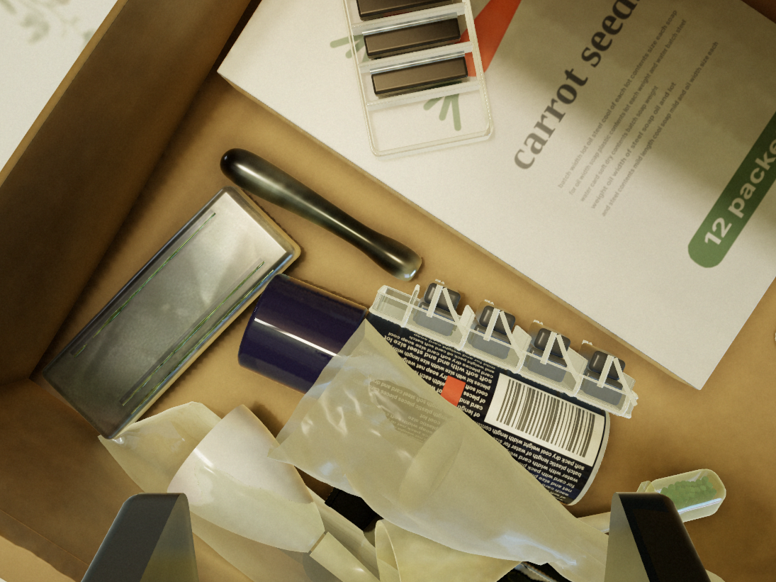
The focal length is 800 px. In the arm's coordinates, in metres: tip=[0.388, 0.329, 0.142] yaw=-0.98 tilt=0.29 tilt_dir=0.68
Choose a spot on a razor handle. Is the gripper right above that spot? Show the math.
Razor handle: at (233, 161)
Going straight down, the gripper lands at: (429, 346)
Gap right in the image ≈ -0.067 m
Gap up in the image ≈ 0.062 m
Image right, in the arm's axes = (cos(yaw), sin(yaw)) = (cos(-0.98), sin(-0.98)) = (0.557, -0.830)
Image up, in the arm's axes = (-sin(yaw), cos(yaw)) = (0.830, 0.557)
Move = gap right × image right + gap up × image up = -0.067 × (0.557, -0.830) + 0.062 × (0.830, 0.557) = (0.014, 0.090) m
Goal = tip + move = (0.388, 0.329) + (0.014, 0.090) = (0.402, 0.419) m
Distance to move = √(0.014² + 0.090²) = 0.091 m
Lined up (within 0.02 m)? 0.091 ≥ 0.02, so no
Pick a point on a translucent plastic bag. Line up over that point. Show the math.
Translucent plastic bag: at (346, 428)
Going straight down, the gripper lands at: (429, 346)
Gap right in the image ≈ -0.021 m
Gap up in the image ≈ -0.016 m
Image right, in the arm's axes = (cos(yaw), sin(yaw)) = (cos(-0.98), sin(-0.98)) = (0.557, -0.830)
Image up, in the arm's axes = (-sin(yaw), cos(yaw)) = (0.830, 0.557)
Move = gap right × image right + gap up × image up = -0.021 × (0.557, -0.830) + (-0.016) × (0.830, 0.557) = (-0.025, 0.009) m
Goal = tip + move = (0.388, 0.329) + (-0.025, 0.009) = (0.363, 0.338) m
Distance to move = √((-0.025)² + 0.009²) = 0.027 m
Lined up before the move (within 0.02 m)? 0.027 ≥ 0.02, so no
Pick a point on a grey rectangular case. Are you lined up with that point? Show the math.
Grey rectangular case: at (234, 268)
Going straight down, the gripper lands at: (429, 346)
Gap right in the image ≈ -0.066 m
Gap up in the image ≈ 0.025 m
Image right, in the arm's axes = (cos(yaw), sin(yaw)) = (cos(-0.98), sin(-0.98)) = (0.557, -0.830)
Image up, in the arm's axes = (-sin(yaw), cos(yaw)) = (0.830, 0.557)
Move = gap right × image right + gap up × image up = -0.066 × (0.557, -0.830) + 0.025 × (0.830, 0.557) = (-0.016, 0.069) m
Goal = tip + move = (0.388, 0.329) + (-0.016, 0.069) = (0.372, 0.398) m
Distance to move = √((-0.016)² + 0.069²) = 0.071 m
Lined up (within 0.02 m)? 0.071 ≥ 0.02, so no
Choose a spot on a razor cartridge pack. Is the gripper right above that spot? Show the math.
Razor cartridge pack: at (498, 344)
Going straight down, the gripper lands at: (429, 346)
Gap right in the image ≈ 0.022 m
Gap up in the image ≈ 0.003 m
Image right, in the arm's axes = (cos(yaw), sin(yaw)) = (cos(-0.98), sin(-0.98)) = (0.557, -0.830)
Image up, in the arm's axes = (-sin(yaw), cos(yaw)) = (0.830, 0.557)
Move = gap right × image right + gap up × image up = 0.022 × (0.557, -0.830) + 0.003 × (0.830, 0.557) = (0.015, -0.017) m
Goal = tip + move = (0.388, 0.329) + (0.015, -0.017) = (0.403, 0.312) m
Distance to move = √(0.015² + (-0.017)²) = 0.023 m
Lined up (within 0.02 m)? 0.023 ≥ 0.02, so no
